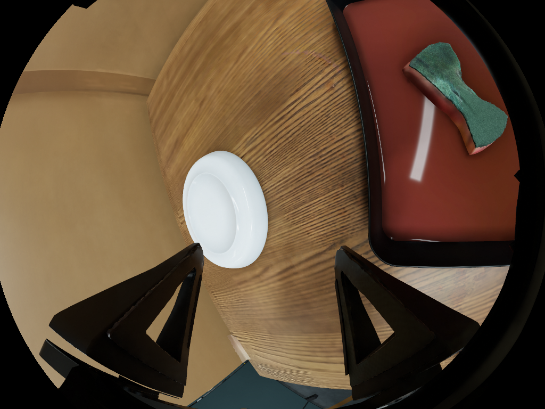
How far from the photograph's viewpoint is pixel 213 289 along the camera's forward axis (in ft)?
1.163

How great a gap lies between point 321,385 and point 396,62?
0.470 metres

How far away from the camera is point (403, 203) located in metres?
0.140

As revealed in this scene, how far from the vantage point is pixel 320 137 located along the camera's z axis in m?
0.184

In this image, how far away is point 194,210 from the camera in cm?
29.8

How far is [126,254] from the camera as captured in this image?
0.282 meters

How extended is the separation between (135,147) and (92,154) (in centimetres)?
11.4

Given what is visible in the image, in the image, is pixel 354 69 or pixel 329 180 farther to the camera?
pixel 329 180

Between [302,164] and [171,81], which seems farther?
[171,81]

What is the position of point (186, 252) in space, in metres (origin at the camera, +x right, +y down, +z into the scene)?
(-0.039, 0.022, 0.080)

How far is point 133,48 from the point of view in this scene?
26.6 centimetres

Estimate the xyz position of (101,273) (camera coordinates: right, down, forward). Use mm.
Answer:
(-297, 120, 231)

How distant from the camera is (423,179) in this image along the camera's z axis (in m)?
0.126

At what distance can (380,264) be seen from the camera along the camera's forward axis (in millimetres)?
167

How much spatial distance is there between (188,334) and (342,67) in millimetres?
242

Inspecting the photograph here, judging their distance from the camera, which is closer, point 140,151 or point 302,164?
point 302,164

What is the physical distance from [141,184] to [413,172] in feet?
1.525
